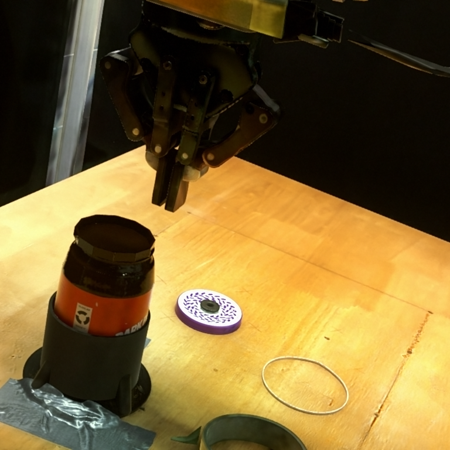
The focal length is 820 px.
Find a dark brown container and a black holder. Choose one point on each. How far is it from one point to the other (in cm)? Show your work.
Dark brown container: at (114, 283), depth: about 59.4 cm
Black holder: at (82, 367), depth: about 61.7 cm
Difference in the image plane: about 7.0 cm
Depth difference = 61.7 - 59.4 = 2.3 cm
Total distance = sqrt(difference in the image plane^2 + depth difference^2) = sqrt(7.0^2 + 2.3^2) = 7.4 cm
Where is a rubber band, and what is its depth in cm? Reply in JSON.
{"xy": [297, 358], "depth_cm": 76.5}
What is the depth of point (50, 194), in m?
0.951
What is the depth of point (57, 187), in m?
0.974
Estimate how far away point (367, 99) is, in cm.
118.4
